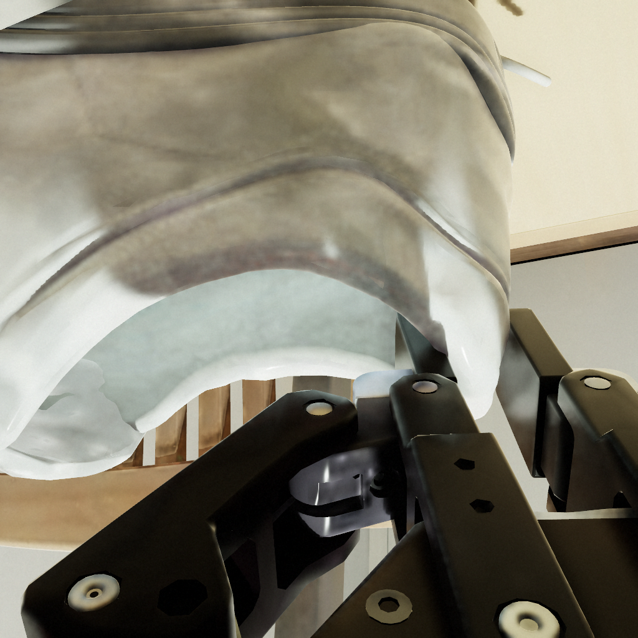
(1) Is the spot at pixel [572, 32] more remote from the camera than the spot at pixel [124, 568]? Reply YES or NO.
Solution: YES.
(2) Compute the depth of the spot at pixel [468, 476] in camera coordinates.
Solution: It's 0.091 metres away.
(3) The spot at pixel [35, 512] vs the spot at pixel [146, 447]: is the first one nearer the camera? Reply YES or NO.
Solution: YES.
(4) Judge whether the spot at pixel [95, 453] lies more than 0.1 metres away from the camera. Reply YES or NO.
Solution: YES.
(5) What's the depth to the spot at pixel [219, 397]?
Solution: Its depth is about 0.548 metres.
